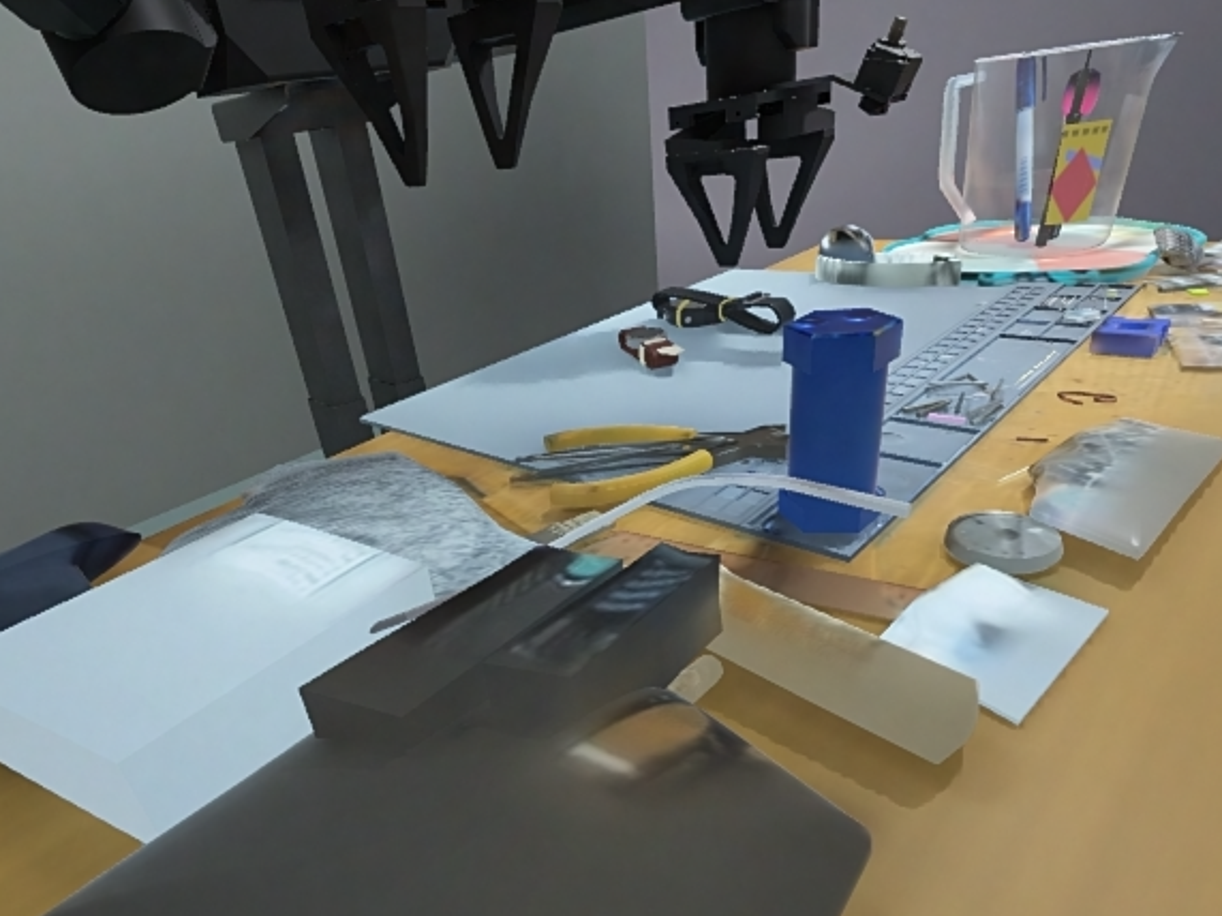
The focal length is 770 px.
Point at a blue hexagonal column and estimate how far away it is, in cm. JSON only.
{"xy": [833, 388], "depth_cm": 27.6}
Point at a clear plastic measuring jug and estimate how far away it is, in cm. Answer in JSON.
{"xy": [1041, 180], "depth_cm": 58.6}
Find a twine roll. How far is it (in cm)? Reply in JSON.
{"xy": [946, 715], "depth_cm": 19.1}
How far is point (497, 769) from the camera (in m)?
0.165
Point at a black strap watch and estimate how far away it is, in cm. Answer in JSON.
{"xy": [709, 307], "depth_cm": 57.5}
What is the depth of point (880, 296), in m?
0.596
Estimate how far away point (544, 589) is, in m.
0.212
